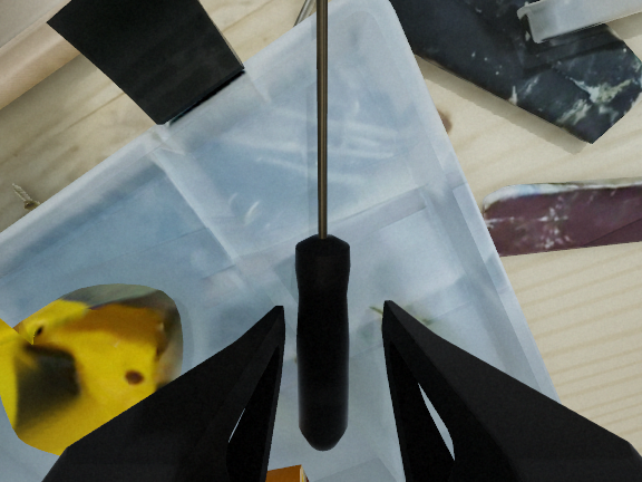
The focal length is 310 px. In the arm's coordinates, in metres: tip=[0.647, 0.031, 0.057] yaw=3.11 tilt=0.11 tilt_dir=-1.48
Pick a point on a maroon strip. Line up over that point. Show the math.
Maroon strip: at (604, 211)
Spot straight below the gripper: (333, 311)
Gap right in the picture: about 0.130 m
Gap up in the picture: about 0.029 m
Picture right, in the arm's axes = (cos(yaw), sin(yaw)) = (cos(3.11), sin(3.11)) = (-1.000, 0.032)
Picture up, in the arm's axes = (-sin(yaw), cos(yaw)) = (-0.032, -1.000)
Move = gap right * picture right + gap up * picture up = 0.130 * (-1.000, 0.032) + 0.029 * (-0.032, -1.000) = (-0.131, -0.025) m
Goal = tip + move = (0.647, 0.031) + (-0.131, -0.025) = (0.516, 0.006) m
Distance to move = sqrt((-0.131)^2 + (-0.025)^2) = 0.133 m
Already lined up (within 0.02 m)? 0.133 >= 0.02, so no
